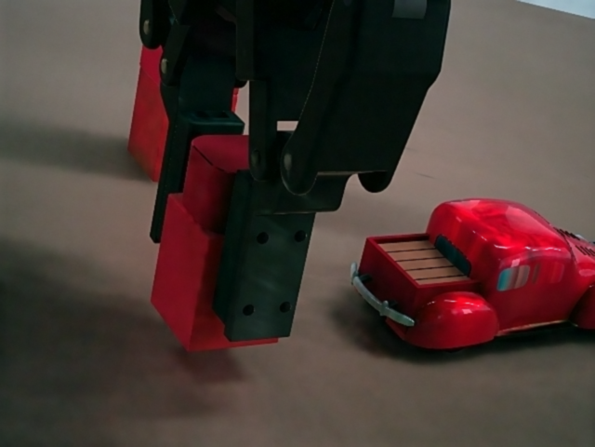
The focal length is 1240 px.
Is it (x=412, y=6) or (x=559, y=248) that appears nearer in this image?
(x=412, y=6)

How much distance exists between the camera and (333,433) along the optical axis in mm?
379

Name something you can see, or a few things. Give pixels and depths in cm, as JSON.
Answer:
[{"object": "red toy car", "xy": [485, 259], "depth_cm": 42.6}]

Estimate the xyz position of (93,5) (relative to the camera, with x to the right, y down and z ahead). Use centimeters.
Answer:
(-11.4, -12.2, 69.4)

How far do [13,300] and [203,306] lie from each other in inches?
3.01

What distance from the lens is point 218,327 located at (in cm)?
37.6

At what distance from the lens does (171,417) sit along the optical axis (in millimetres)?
369

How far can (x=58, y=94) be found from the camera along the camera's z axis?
57.0cm

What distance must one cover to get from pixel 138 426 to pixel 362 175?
10.2cm

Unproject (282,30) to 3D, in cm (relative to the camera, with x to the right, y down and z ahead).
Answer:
(-0.4, -5.1, 32.5)

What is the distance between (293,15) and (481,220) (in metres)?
0.14

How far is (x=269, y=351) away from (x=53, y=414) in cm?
8.2

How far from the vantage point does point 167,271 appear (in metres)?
0.39

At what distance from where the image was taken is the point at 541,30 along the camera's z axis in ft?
2.74

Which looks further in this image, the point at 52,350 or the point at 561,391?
the point at 561,391

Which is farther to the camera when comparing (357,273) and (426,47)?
(357,273)

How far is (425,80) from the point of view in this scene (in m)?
0.30

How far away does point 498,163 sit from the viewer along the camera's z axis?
1.982ft
